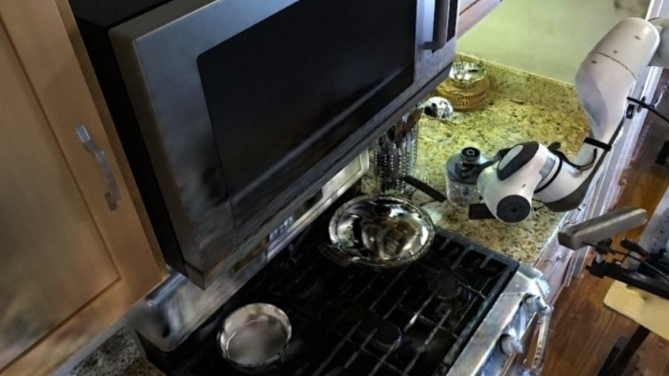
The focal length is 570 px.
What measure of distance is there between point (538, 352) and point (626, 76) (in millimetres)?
676

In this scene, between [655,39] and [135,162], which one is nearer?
[135,162]

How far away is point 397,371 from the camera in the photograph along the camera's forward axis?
126.1 cm

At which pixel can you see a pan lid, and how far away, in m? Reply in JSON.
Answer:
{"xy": [378, 222], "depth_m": 1.469}

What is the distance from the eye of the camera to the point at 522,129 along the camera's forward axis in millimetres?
1953

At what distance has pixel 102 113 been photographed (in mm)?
687

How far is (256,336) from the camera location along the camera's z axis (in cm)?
134.2

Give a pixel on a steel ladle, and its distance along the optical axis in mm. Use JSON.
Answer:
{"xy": [440, 105], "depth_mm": 1665}

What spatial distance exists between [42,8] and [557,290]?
2223mm

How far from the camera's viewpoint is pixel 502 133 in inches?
76.52

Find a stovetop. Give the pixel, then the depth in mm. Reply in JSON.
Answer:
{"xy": [447, 360], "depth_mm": 1283}

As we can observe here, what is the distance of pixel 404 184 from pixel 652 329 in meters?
0.76

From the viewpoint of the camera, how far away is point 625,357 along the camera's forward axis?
6.707ft

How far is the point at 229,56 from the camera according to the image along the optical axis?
698 millimetres

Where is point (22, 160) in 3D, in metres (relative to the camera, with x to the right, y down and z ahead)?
(-0.339, -0.030, 0.614)

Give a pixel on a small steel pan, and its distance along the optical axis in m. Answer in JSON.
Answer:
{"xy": [255, 338], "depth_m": 1.337}

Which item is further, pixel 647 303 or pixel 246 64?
pixel 647 303

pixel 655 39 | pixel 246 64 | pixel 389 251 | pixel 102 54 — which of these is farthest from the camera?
pixel 389 251

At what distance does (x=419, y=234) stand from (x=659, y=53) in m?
0.66

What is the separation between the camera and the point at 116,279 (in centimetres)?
78.9

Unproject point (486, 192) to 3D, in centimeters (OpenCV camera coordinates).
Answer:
(33.6, 0.9, 126.7)
